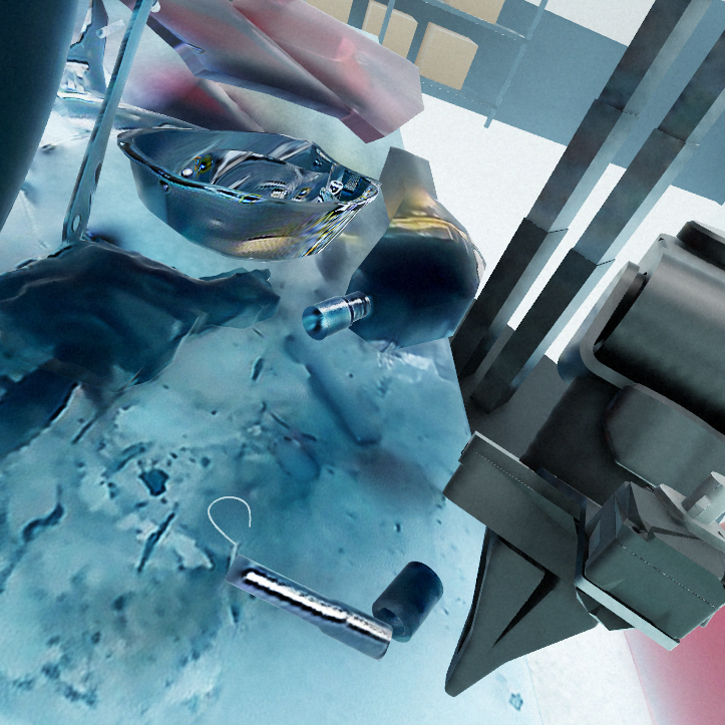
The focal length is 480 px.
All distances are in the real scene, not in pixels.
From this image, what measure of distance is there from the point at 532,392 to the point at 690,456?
925 millimetres

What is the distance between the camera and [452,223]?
1.531 feet

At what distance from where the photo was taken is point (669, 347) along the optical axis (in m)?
0.18

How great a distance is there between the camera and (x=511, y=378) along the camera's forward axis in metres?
0.89

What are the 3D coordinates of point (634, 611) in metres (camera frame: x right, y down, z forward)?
(0.065, 0.060, 0.115)

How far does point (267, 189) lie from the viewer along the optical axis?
0.51 m

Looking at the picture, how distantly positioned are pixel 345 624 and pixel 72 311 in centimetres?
24.6

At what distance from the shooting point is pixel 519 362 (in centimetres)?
87.3

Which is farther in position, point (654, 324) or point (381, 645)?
point (381, 645)

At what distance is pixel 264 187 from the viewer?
504 millimetres

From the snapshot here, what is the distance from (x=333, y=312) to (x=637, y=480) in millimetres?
232

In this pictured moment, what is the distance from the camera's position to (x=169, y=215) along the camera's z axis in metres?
0.41

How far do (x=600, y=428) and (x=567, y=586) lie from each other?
2.37 inches

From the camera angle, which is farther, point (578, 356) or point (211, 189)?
point (211, 189)

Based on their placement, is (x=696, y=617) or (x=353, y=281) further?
(x=353, y=281)

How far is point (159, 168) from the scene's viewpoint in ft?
1.27

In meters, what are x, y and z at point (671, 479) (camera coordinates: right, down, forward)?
(0.112, 0.042, 0.173)
